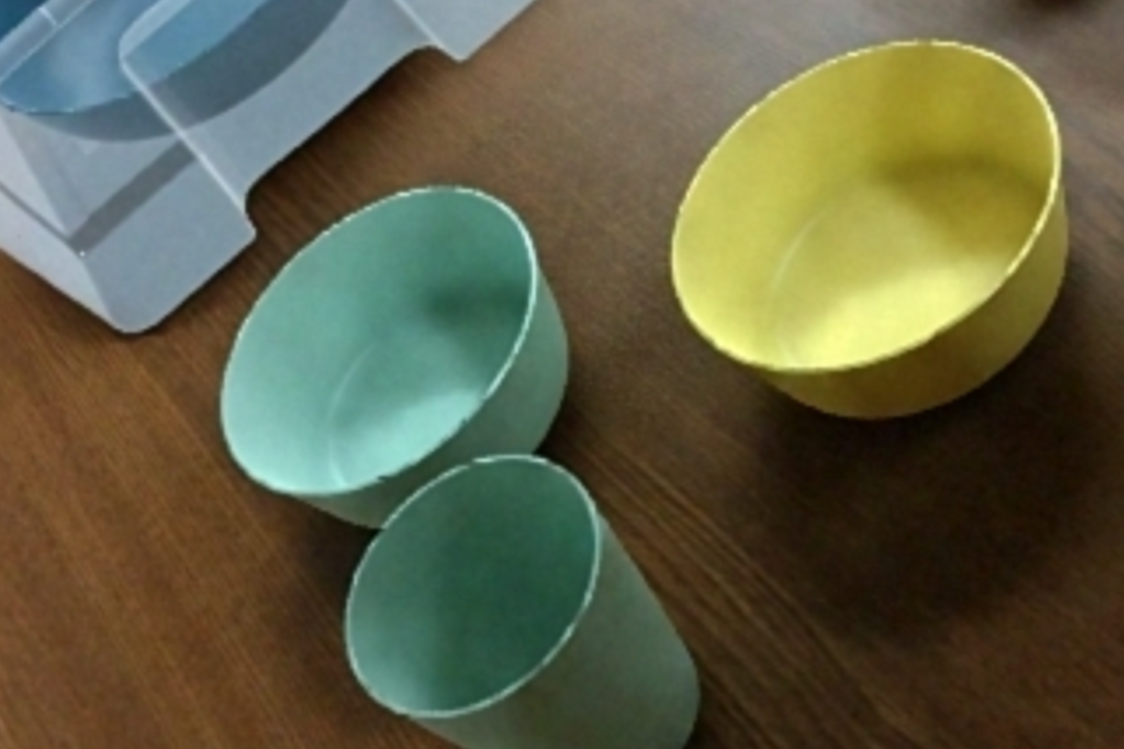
[INFO] breadth of the yellow bowl seen at x=905, y=155: 0.119 m
[INFO] direct distance the yellow bowl seen at x=905, y=155–the green cup seen at x=481, y=610: 0.199 m
